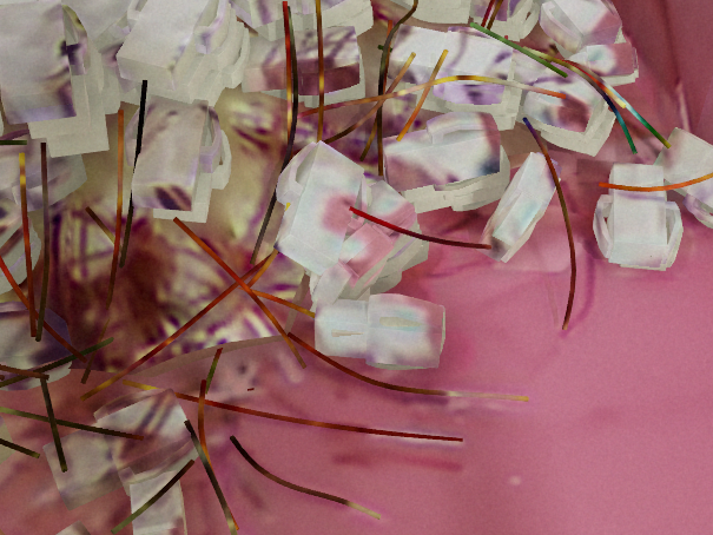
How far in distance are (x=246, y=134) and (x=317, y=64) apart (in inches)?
0.92

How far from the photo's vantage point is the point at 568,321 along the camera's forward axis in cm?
25.1

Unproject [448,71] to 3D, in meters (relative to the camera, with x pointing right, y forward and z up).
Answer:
(0.022, 0.253, 0.046)

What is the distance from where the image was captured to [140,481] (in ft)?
0.704

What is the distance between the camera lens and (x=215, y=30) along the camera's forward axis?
0.765 feet

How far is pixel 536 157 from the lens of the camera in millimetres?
253

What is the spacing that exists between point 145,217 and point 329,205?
4.1cm

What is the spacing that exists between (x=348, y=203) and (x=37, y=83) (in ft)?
0.232

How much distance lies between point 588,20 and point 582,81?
34mm

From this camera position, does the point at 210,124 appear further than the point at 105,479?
Yes

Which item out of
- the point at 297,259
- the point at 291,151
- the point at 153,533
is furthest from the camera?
the point at 291,151

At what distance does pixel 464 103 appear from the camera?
0.255 m

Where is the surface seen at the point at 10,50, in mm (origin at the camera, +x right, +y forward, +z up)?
(-69, 215, 43)

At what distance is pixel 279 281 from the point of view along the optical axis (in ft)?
0.809

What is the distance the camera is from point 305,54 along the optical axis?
252mm

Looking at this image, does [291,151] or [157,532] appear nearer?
[157,532]

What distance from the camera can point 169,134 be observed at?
23.2 centimetres
